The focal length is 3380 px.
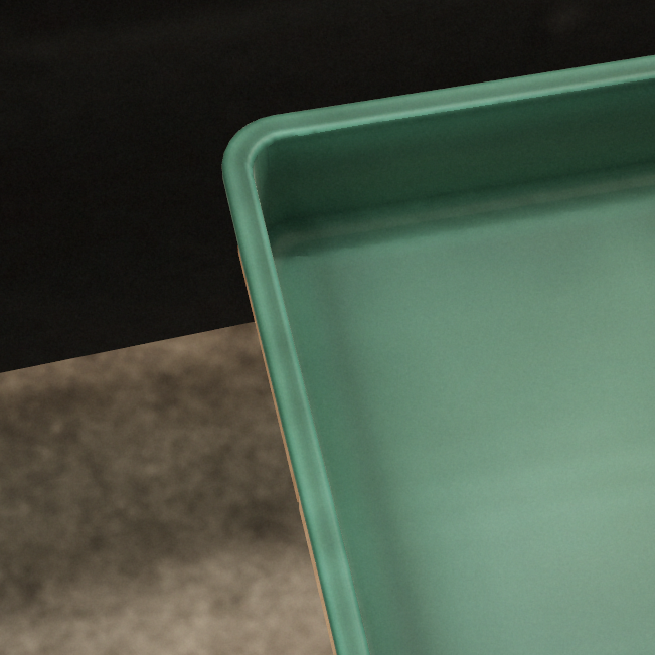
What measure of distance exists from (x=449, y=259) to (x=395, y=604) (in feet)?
0.589

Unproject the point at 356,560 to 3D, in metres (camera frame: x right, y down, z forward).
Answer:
(0.013, 0.101, 1.458)

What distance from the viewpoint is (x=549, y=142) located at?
153.6 centimetres

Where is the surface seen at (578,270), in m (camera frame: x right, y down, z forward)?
(0.114, -0.026, 1.540)

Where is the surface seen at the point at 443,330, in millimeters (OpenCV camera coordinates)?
(52, 1, 1522)

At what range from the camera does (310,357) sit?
59.60 inches

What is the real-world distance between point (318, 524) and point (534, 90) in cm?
24.2

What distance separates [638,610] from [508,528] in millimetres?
67

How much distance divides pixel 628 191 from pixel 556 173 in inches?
1.39

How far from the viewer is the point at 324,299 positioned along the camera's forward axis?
1531 mm

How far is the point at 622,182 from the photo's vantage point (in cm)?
156.5

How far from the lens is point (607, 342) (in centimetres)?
151.9

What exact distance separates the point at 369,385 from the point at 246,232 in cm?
9.6

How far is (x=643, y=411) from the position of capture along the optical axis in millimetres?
1500

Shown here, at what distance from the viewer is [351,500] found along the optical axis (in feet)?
4.837

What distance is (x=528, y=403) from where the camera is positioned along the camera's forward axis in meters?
1.501

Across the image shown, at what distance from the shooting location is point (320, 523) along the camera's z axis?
54.61 inches

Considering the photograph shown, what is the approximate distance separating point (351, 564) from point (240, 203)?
0.164 metres
